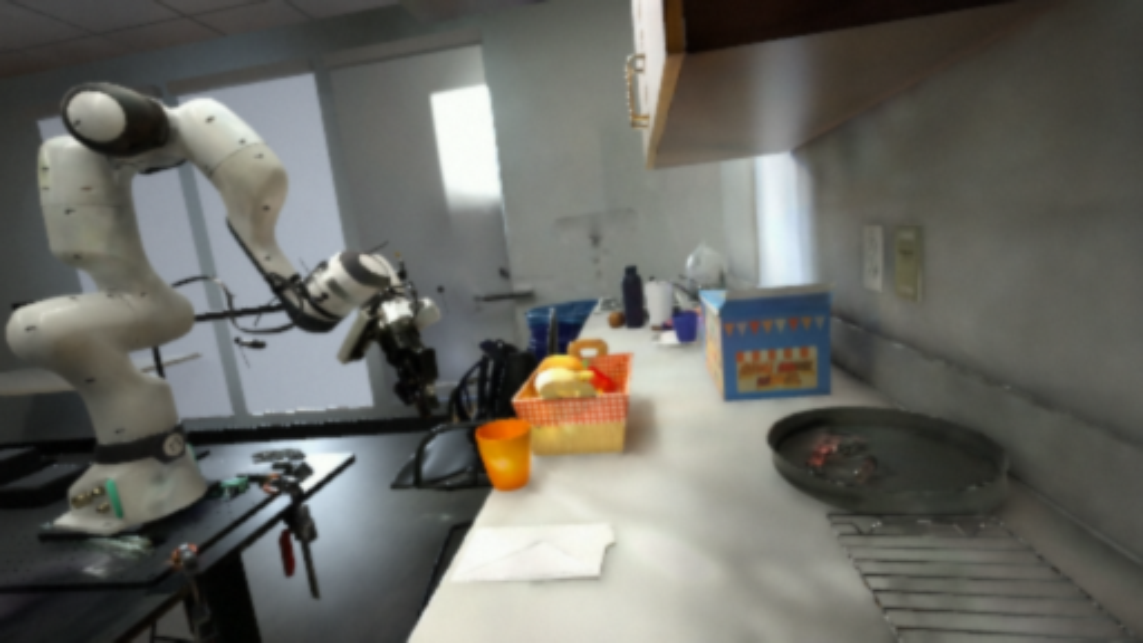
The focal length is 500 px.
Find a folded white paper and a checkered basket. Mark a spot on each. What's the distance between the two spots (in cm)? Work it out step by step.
Folded white paper: pixel (577, 563), depth ≈ 50.0 cm
Checkered basket: pixel (556, 416), depth ≈ 75.1 cm
Gap in the image plane ≈ 10.4 cm
Depth gap = 75.1 − 50.0 = 25.1 cm
Straight-line distance = √(gap in the image plane² + depth gap²) = √(10.4² + 25.1²) = 27.2 cm
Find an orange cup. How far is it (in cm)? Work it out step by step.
Pixel: (507, 469)
Opposite edges: (503, 419), (503, 490)
Apparent size = 490 − 419 = 71 px
Actual size ≈ 10.1 cm
Distance from the camera = focal length × actual size / apparent size = 500 × 10.1 / 71 = 71.1 cm
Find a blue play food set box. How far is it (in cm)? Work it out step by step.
Pixel: (740, 362)
Opposite edges: (767, 288), (775, 397)
Apparent size = √((775 − 767)² + (397 − 288)²) = 109 px
Actual size ≈ 20.3 cm
Distance from the camera = focal length × actual size / apparent size = 500 × 20.3 / 109 = 93.1 cm
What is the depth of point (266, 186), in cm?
83.5
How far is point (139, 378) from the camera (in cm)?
83.1
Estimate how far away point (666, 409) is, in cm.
92.5
